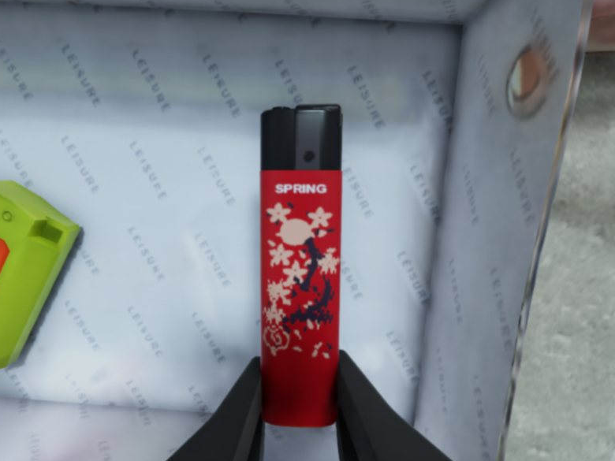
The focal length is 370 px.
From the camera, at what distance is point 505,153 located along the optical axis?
11.1cm

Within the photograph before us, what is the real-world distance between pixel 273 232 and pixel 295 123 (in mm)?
26

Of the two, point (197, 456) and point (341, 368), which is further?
point (341, 368)

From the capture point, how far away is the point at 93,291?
0.491 feet

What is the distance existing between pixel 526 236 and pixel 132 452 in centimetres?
14.8

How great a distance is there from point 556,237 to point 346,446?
135 millimetres

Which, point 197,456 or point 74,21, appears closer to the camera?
point 197,456

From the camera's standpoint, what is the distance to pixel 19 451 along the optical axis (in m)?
0.13

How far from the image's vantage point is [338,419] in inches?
3.83

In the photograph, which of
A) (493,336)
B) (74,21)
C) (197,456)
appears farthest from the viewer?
(74,21)

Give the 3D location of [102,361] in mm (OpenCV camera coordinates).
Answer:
(-89, 57, 155)

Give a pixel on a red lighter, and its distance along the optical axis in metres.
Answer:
[299,156], 0.089 metres

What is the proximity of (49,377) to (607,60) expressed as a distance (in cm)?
27.3

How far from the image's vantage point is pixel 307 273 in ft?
0.30

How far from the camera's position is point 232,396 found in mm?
83

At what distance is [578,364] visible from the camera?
6.70 inches

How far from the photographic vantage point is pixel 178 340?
15.5cm

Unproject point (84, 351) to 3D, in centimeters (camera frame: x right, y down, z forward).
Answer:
(-9.6, 5.2, 15.4)
